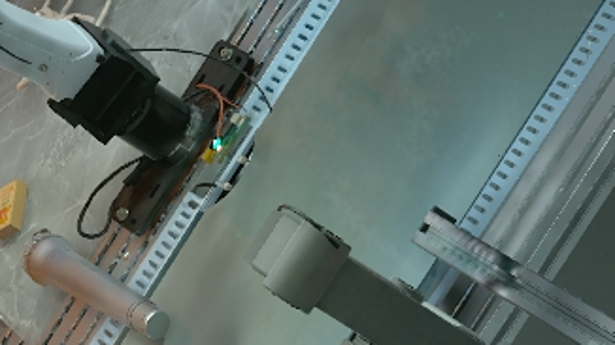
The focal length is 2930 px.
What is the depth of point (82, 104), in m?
2.71
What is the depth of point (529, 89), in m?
2.41
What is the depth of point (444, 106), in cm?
249.2
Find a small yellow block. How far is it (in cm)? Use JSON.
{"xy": [6, 215], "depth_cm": 296.2}
